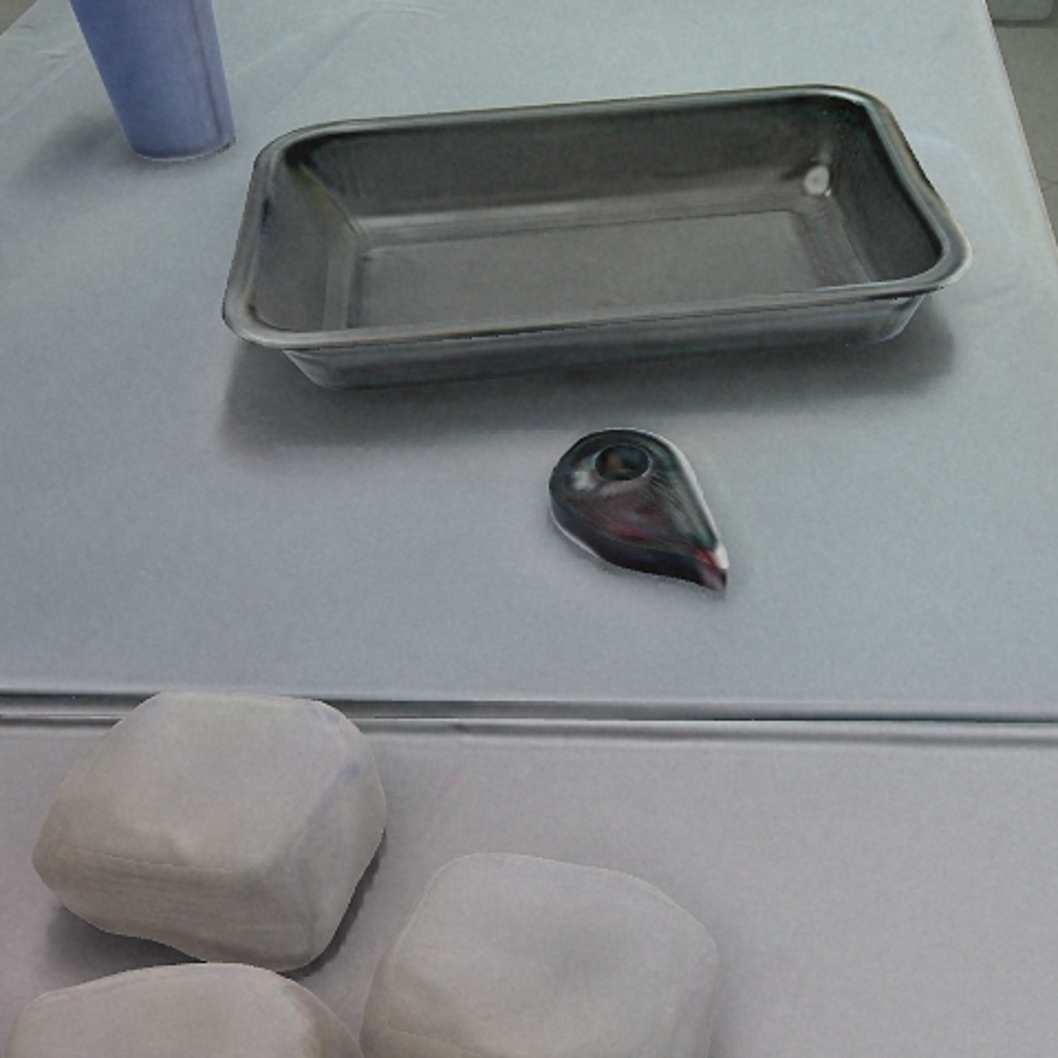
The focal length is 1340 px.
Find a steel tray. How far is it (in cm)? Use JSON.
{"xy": [832, 236], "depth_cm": 66.5}
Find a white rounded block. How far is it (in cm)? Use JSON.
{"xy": [267, 869], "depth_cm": 34.7}
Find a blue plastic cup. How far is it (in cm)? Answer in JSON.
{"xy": [157, 78], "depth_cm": 71.5}
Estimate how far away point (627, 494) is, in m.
0.497
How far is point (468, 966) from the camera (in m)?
0.323
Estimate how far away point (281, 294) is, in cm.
57.8
